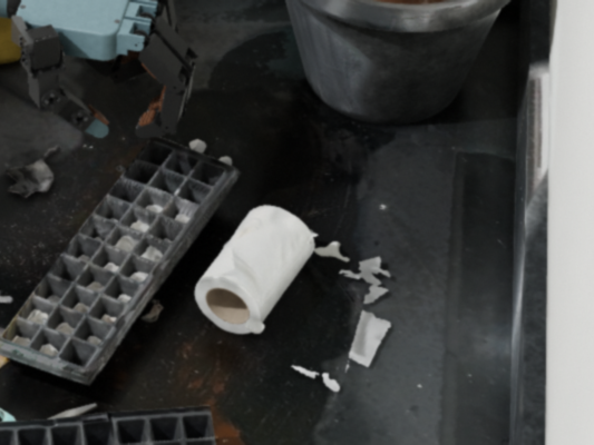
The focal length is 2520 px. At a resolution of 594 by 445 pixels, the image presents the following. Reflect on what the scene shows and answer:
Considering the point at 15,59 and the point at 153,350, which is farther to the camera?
the point at 15,59

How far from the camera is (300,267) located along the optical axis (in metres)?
2.195

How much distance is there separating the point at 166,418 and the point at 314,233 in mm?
252

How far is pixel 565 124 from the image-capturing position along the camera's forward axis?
210.1 cm

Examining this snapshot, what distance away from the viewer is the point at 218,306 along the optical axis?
7.134ft

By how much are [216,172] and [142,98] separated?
15.4 centimetres

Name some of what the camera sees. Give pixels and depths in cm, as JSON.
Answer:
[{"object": "grey seed tray", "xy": [165, 172], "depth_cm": 225.8}, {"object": "grey paper scrap", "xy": [38, 170], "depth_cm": 229.4}, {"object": "white paper roll", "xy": [225, 287], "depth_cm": 214.1}, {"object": "torn white paper scrap", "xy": [376, 327], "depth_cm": 218.5}]

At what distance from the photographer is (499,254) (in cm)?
226.4

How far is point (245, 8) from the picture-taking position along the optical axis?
2.482 metres

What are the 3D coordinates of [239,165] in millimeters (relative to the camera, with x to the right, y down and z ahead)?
(-53, -53, 2324)

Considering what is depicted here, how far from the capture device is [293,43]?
8.034 feet

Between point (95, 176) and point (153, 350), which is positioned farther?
point (95, 176)

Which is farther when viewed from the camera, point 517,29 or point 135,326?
point 517,29

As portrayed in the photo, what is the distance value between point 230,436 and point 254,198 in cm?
28.4

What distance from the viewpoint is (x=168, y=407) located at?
2112mm

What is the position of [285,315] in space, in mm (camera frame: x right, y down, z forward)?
(-10, 81, 2195)

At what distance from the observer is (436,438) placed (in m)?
2.106

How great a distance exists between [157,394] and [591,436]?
537 mm
